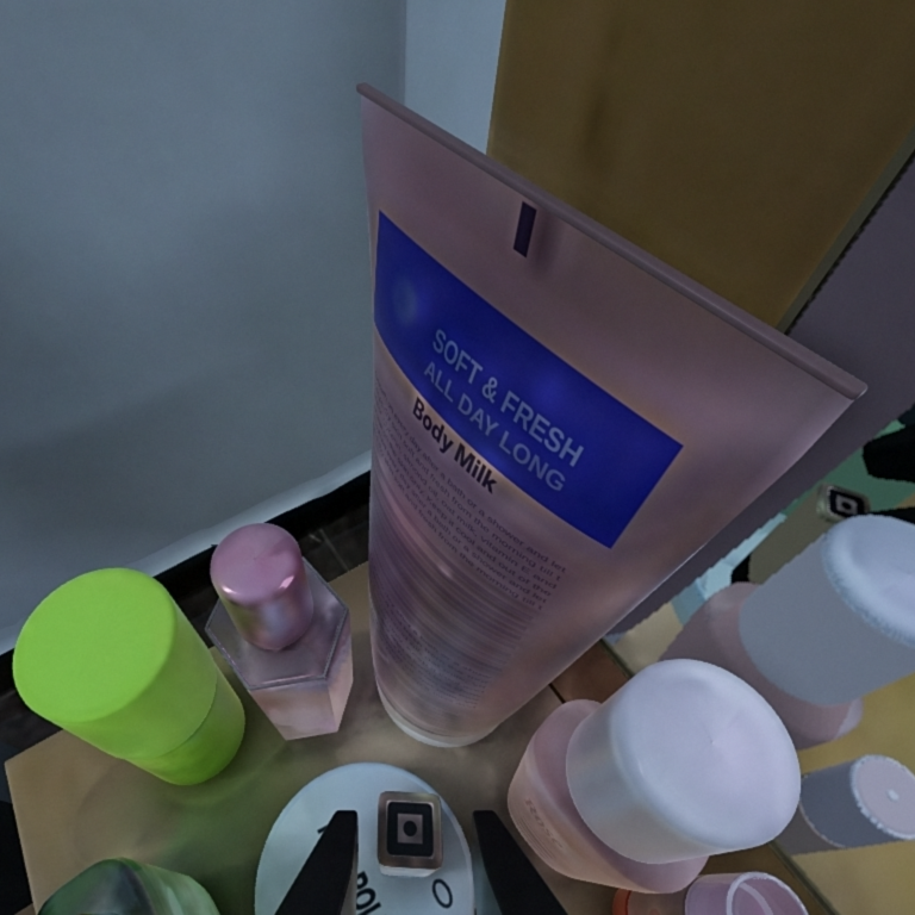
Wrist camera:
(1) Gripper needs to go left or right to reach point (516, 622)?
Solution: right
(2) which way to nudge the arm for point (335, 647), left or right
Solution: left
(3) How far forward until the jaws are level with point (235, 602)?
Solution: 2.0 cm
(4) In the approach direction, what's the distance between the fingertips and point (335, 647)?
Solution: 4.1 cm
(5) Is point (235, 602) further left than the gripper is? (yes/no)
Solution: yes
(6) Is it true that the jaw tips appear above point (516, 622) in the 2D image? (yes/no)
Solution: no
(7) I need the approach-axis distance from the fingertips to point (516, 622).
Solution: 0.7 cm
